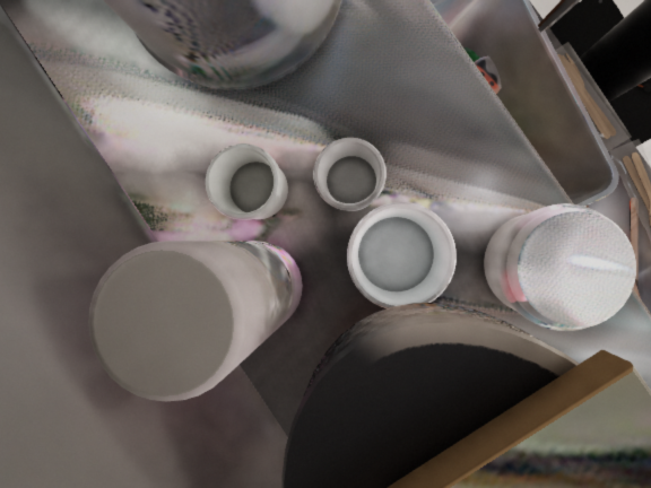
How far is the white cylindrical container seen at 579,270 from where the picture was taken? Measure in centimetres. Roughly is fine. Don't use digits.
Answer: Twenty-one centimetres.
Between the spot at 411,225 and the pale grey jar seen at 156,322, what's closest to the camera?
Answer: The pale grey jar seen at 156,322.
What's the distance to the spot at 544,261 from the camera position? Measure in centimetres. Roughly is fine. Don't use digits.
Answer: Twenty-one centimetres.
Is the small white ramekin seen at 352,185 nearer the camera than the spot at 564,305, or is it the reverse?
Answer: The spot at 564,305.
What's farther from the viewpoint: the spot at 613,20 or the spot at 302,426?
Answer: The spot at 613,20.
